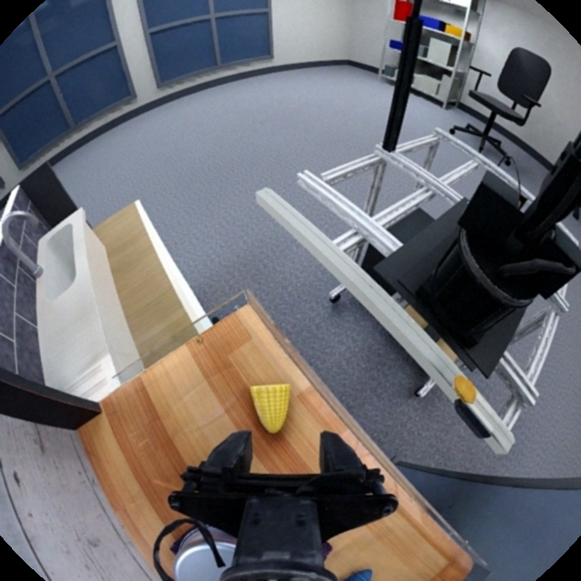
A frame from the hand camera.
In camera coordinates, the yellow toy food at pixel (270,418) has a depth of 18.7 centimetres.
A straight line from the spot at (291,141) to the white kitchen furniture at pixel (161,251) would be 144.4 centimetres long.
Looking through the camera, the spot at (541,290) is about 14.6 centimetres away.
